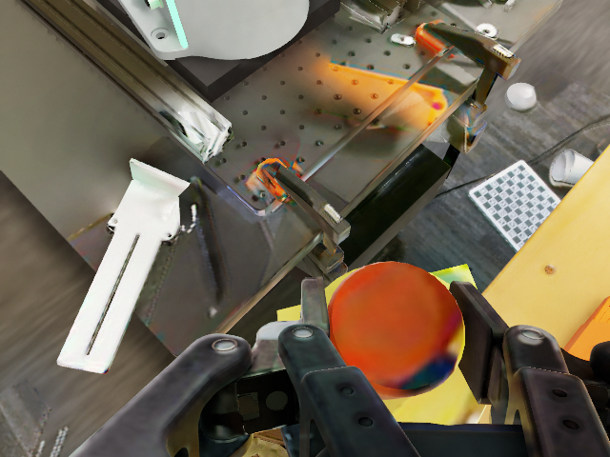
How far forward is the white bracket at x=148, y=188, measured from the fingertips along where the gripper points? [cm] Answer in JSON.
Answer:
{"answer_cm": 29.8}
Check: the white bracket lies to the left of the end effector? Answer in JSON.
Answer:
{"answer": true}
